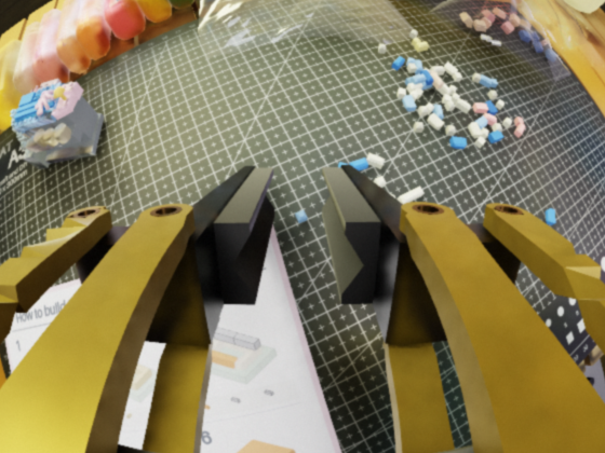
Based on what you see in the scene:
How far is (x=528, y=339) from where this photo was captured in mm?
21

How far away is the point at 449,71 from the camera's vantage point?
6.47 inches

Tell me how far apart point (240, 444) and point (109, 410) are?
0.417ft

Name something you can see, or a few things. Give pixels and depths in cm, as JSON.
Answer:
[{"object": "empty clear bag", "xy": [225, 24], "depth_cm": 16.1}]

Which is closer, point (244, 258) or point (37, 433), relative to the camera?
point (37, 433)

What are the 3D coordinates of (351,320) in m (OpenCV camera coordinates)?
(0.021, 0.040, 0.131)

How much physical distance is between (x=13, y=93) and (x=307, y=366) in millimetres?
254

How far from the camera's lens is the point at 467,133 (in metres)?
0.156

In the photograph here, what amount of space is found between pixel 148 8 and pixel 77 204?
0.139m

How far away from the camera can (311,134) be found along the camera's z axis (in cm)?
15.4

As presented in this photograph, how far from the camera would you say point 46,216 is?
0.143m

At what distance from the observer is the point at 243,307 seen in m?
0.131

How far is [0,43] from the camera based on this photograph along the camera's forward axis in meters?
0.201

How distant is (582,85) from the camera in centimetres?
17.3

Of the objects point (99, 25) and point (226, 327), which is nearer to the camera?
point (226, 327)

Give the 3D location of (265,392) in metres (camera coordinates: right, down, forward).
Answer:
(-0.015, 0.069, 0.121)

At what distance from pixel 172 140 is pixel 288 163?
63mm

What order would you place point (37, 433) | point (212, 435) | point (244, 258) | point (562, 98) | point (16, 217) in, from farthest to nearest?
1. point (562, 98)
2. point (16, 217)
3. point (212, 435)
4. point (244, 258)
5. point (37, 433)
